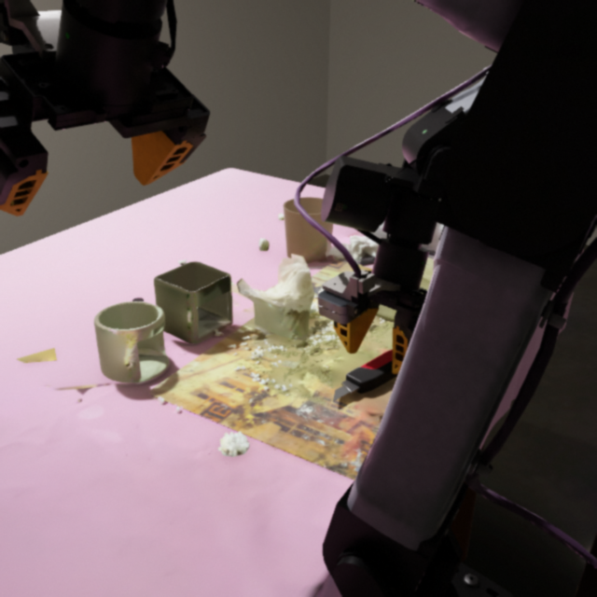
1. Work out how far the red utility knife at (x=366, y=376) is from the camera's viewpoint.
32 in or so.
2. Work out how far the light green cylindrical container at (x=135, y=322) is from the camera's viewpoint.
34 in or so.
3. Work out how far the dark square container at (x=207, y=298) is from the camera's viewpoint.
36 in or so.
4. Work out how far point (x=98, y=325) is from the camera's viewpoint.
32 in or so.
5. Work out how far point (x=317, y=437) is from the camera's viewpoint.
29 in or so.
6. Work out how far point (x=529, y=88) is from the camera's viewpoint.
11 in or so.
